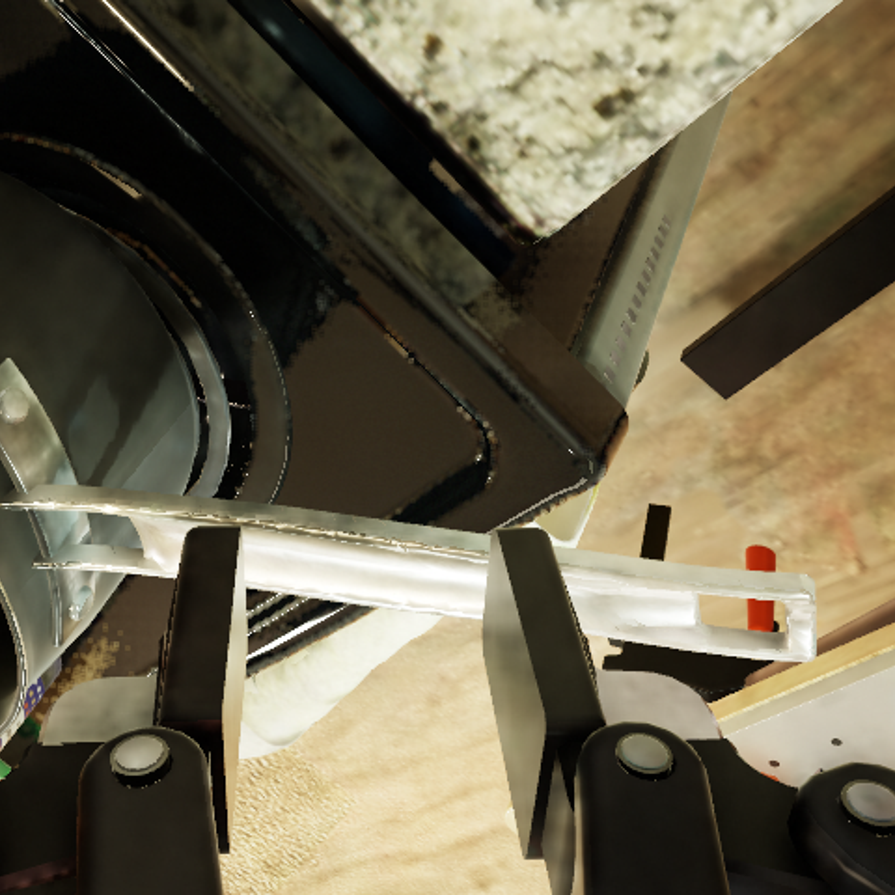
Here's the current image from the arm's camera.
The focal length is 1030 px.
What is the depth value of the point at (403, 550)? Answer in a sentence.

That's 8.7 in.

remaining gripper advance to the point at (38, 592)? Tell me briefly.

4.7 in along the approach axis.

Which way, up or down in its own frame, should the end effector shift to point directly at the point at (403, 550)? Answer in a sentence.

To aim directly at the point at (403, 550), the end effector must shift, in its own frame, down.

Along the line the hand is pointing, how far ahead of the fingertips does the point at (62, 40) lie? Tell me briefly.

Something like 8.5 in.

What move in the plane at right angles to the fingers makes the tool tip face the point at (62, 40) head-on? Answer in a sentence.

Shift it 3.3 in to the left and 1.6 in up.

